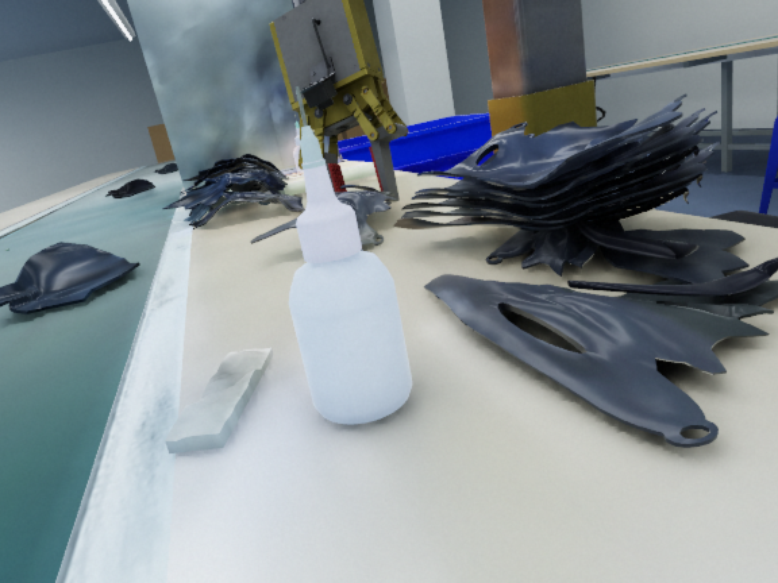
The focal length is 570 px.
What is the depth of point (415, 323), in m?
0.29
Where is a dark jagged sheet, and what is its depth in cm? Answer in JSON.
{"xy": [74, 280], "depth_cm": 56.7}
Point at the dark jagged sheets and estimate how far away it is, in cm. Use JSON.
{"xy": [528, 172], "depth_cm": 34.7}
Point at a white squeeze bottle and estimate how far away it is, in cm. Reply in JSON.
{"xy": [358, 309], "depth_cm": 19.2}
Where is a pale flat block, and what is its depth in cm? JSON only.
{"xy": [216, 425], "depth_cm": 21.5}
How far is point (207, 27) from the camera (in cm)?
108.0
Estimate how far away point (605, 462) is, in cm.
16.2
